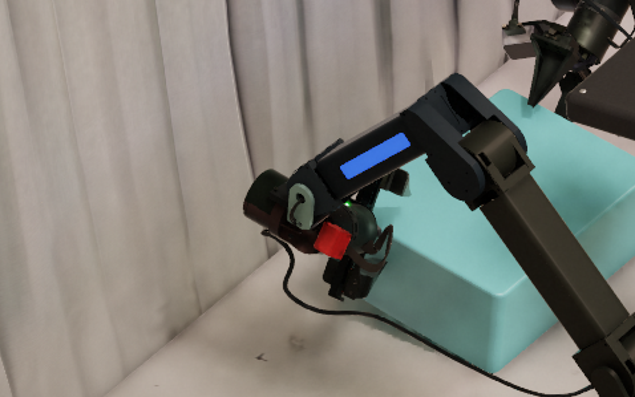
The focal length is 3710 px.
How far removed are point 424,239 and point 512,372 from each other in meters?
0.18

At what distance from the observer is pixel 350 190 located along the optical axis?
400.6 cm

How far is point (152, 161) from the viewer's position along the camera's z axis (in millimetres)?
4232

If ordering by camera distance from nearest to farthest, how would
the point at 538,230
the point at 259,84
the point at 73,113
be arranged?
the point at 538,230
the point at 73,113
the point at 259,84

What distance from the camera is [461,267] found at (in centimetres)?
422.7

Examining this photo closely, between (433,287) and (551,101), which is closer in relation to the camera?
(433,287)

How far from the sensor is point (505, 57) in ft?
15.80

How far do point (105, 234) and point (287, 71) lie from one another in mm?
340

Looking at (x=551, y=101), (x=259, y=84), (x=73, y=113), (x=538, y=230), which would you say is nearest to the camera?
(x=538, y=230)

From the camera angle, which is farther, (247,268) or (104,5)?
(247,268)

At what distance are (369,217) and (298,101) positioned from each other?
1.022ft

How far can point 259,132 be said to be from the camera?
4405 millimetres

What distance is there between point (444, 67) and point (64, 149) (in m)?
0.74

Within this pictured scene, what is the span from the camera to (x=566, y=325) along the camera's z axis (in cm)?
388.8

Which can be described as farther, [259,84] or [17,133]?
[259,84]

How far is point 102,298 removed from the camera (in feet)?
13.88

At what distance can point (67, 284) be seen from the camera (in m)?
4.17

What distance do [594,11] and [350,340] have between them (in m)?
0.50

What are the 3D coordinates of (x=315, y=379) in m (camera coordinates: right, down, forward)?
(-0.002, 0.208, 4.277)

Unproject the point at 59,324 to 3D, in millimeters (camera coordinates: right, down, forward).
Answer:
(-290, 142, 4169)

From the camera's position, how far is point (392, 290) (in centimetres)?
429.6

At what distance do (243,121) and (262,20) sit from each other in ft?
0.43

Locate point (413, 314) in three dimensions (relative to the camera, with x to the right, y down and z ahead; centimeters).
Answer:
(11.1, 13.3, 429.0)
